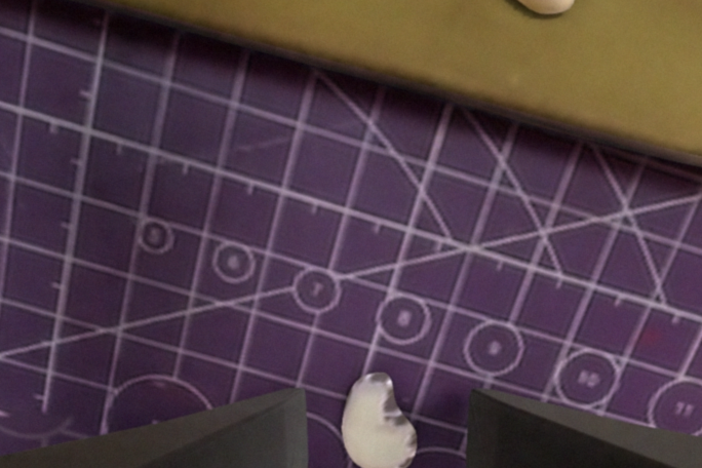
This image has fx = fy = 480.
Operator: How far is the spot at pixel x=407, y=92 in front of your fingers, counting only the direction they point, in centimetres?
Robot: 0.9 cm
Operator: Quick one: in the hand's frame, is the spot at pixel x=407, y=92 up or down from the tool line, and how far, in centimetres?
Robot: 5.0 cm up
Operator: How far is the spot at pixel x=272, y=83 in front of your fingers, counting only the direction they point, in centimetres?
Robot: 0.9 cm
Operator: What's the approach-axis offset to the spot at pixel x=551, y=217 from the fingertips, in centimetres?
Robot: 0.8 cm
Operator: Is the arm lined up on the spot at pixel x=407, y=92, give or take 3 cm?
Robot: no
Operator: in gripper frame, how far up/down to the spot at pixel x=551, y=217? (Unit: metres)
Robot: 0.032 m up
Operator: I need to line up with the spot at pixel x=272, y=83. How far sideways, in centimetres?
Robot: 1.7 cm left
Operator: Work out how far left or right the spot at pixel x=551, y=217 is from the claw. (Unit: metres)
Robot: 0.025 m right
